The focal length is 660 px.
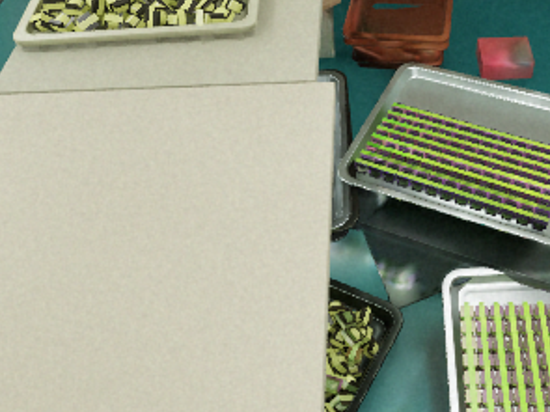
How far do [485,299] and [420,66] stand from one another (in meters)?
0.47

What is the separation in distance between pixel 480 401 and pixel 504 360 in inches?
2.54

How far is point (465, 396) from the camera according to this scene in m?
0.82

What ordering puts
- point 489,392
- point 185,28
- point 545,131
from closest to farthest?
point 185,28 < point 489,392 < point 545,131

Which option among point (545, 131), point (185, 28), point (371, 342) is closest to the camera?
point (185, 28)

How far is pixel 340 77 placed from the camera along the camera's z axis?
3.974 feet

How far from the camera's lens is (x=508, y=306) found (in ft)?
2.89

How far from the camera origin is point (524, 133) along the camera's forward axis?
1052 millimetres

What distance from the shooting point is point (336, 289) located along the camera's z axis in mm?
945

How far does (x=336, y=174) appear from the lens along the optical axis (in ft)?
3.55

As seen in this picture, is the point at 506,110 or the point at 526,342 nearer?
the point at 526,342

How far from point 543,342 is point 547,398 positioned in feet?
0.25

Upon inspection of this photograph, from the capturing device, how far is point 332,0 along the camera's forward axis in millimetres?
1184

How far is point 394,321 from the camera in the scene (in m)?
0.89

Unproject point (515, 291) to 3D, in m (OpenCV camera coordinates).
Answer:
(0.345, 0.125, 0.912)

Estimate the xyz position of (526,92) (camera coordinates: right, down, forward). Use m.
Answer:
(0.437, -0.198, 1.088)

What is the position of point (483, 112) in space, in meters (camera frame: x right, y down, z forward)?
(0.361, -0.161, 1.098)

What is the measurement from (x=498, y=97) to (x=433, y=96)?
0.12 metres

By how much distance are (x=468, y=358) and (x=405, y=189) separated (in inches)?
11.79

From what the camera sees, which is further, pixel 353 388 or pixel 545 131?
pixel 545 131

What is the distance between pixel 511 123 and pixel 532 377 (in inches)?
17.73

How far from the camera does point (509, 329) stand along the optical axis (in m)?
0.86

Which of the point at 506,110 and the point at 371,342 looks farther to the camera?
the point at 506,110
